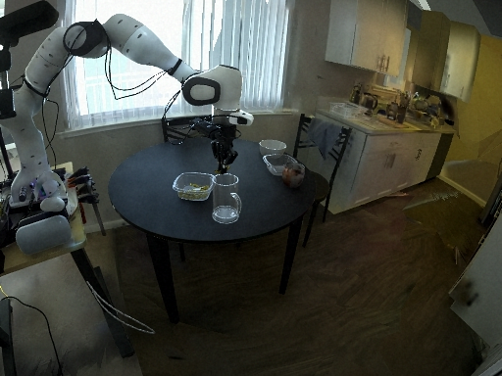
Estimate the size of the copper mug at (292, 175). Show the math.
Actual size ≈ 9.8 cm
Opposite edges: (282, 175), (303, 175)
Size in the image = 303 - 282 = 21 px
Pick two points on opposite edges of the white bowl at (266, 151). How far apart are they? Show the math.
Actual size ≈ 14.7 cm
Opposite edges: (260, 148), (286, 148)
Size in the image = 286 - 260 = 26 px
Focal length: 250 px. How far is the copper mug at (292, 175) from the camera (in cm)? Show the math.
Distance from the camera = focal length · actual size / size in the image = 250 · 9.8 / 21 = 116.7 cm
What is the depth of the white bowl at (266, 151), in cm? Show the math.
Distance from the camera = focal length · actual size / size in the image = 250 · 14.7 / 26 = 141.3 cm
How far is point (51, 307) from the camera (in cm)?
111.8
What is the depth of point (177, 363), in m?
1.029
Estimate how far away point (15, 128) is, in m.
0.527
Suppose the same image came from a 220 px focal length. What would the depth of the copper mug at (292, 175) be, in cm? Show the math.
Distance from the camera = focal length · actual size / size in the image = 220 · 9.8 / 21 = 102.7 cm
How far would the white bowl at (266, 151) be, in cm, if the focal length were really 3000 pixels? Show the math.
Distance from the camera = focal length · actual size / size in the image = 3000 · 14.7 / 26 = 1696.2 cm
